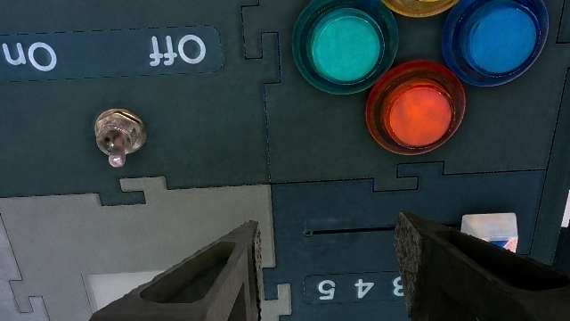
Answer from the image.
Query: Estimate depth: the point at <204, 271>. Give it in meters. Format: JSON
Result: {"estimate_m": 0.116}
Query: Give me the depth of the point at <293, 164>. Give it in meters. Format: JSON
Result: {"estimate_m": 0.183}
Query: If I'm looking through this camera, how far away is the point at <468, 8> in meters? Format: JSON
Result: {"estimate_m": 0.156}
